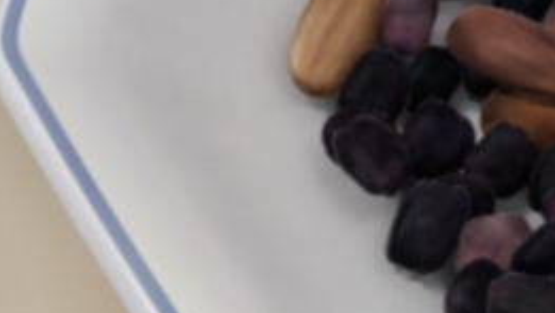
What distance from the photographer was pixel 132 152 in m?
0.34

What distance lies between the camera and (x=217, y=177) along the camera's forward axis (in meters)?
0.35

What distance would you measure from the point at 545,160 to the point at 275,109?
37mm

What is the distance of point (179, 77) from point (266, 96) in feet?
0.05

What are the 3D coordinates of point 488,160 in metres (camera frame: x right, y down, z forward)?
(0.028, 0.001, 0.362)

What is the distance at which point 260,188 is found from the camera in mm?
353

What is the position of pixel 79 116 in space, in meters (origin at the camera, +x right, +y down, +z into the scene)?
(-0.025, -0.005, 0.344)

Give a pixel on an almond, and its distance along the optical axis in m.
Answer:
[517,41], 0.366 m

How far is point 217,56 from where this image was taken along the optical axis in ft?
1.21

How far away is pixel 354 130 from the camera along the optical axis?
0.36 metres

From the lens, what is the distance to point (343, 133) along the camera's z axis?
0.36 metres

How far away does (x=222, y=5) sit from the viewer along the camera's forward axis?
1.215 ft

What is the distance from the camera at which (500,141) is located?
0.36m
